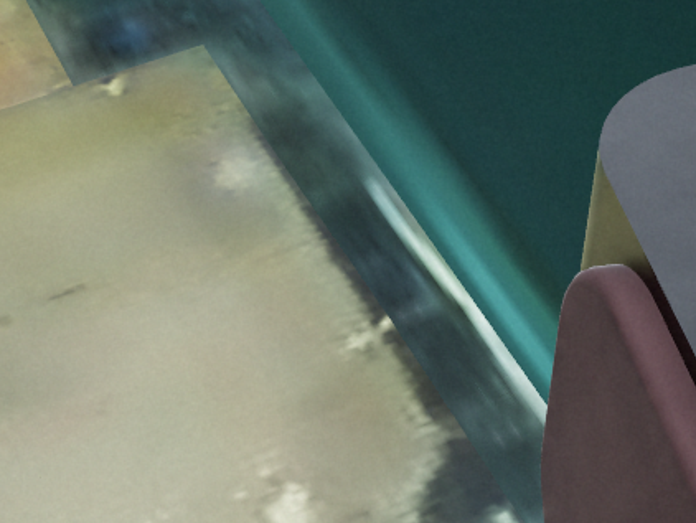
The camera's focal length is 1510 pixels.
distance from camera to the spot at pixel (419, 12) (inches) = 14
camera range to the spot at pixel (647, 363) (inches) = 3
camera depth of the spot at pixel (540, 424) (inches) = 11
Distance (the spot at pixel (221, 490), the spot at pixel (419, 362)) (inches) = 2
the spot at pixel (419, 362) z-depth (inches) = 11
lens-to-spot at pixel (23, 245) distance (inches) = 12
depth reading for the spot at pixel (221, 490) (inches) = 10
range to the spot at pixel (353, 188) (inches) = 12
